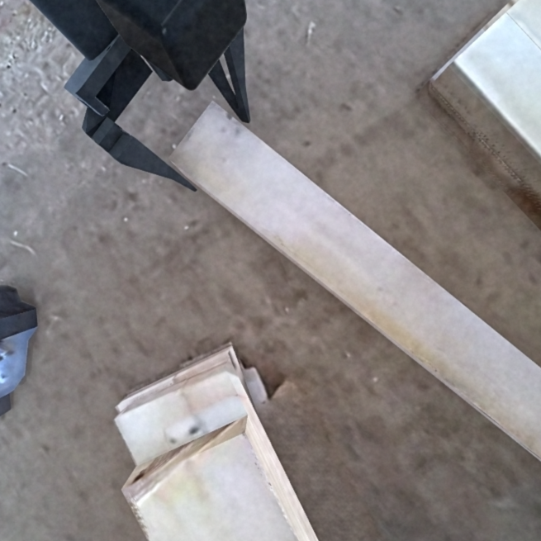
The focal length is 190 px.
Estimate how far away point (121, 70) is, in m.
0.141
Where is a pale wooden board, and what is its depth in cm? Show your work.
Location: (499, 380)
Opposite edges: (375, 327), (421, 271)
Span in the image = √((421 - 375)² + (327 - 271)²) = 72 px
True span ≈ 7.7 cm
Distance from the camera = focal length · true span / span in the image = 190 · 7.7 / 72 = 20.3 cm
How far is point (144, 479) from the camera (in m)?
0.190
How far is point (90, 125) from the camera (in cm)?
14.6
